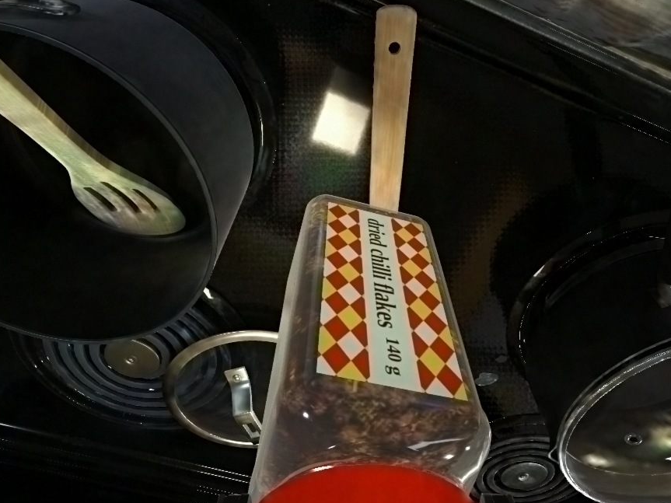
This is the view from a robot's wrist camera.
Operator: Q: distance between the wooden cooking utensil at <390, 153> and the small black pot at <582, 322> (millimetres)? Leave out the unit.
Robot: 190
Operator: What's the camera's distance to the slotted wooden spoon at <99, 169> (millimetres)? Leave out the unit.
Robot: 282
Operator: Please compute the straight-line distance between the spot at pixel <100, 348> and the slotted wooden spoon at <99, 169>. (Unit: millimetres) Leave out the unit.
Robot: 310
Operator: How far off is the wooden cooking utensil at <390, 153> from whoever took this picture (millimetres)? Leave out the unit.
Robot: 332
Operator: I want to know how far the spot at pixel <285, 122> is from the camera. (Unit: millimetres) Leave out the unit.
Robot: 341
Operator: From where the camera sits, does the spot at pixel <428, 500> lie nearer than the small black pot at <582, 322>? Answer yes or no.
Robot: yes
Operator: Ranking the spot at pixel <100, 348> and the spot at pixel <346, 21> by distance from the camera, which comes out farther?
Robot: spot at pixel <100, 348>
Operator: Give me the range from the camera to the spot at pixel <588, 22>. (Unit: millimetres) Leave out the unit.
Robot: 378
